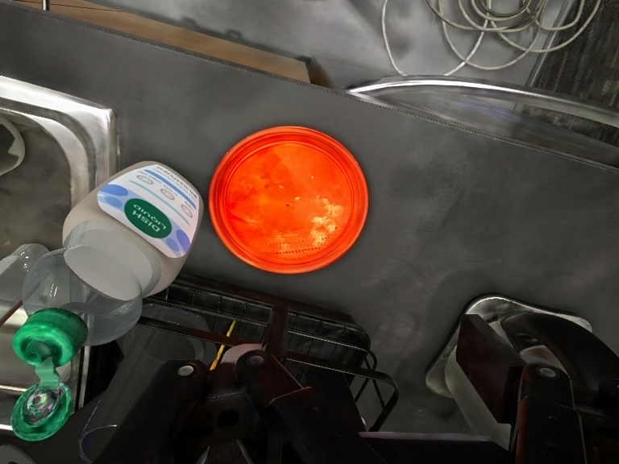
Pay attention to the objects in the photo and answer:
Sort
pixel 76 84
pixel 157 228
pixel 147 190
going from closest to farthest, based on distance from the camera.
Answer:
pixel 157 228, pixel 147 190, pixel 76 84

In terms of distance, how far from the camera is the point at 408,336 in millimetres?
490

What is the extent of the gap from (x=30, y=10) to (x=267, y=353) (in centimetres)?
36.7

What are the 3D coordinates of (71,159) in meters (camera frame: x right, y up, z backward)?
(-0.227, 0.069, -0.374)

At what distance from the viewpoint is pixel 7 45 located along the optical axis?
0.331 m

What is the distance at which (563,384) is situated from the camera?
0.351 ft

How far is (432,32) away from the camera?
3.650ft

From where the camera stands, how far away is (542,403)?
0.092 meters

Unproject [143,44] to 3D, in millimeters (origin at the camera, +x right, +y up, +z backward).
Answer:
(-141, 159, -333)

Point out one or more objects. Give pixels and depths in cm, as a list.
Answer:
- clear dish soap bottle [139,260]: 26.0 cm
- orange plate [263,189]: 39.1 cm
- black dish holder [218,289]: 39.2 cm
- black plate rack [304,360]: 33.6 cm

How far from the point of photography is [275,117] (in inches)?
14.33

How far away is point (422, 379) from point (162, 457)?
1.648 ft

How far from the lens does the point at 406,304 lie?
1.535 feet

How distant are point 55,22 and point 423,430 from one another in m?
0.647

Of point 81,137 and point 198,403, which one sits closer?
point 198,403

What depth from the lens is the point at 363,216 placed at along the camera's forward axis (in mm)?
403

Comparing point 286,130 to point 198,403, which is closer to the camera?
point 198,403

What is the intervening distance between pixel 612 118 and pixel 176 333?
1.711 feet
